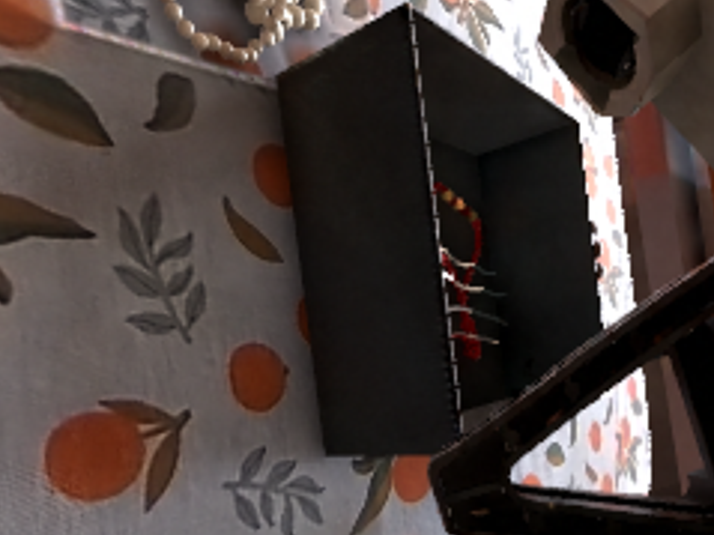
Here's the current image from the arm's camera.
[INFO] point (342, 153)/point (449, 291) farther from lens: point (449, 291)
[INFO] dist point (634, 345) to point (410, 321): 8.5 centimetres
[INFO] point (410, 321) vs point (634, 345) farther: point (410, 321)
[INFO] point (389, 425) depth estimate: 17.8 centimetres
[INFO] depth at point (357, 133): 19.1 centimetres
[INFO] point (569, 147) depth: 27.3 centimetres
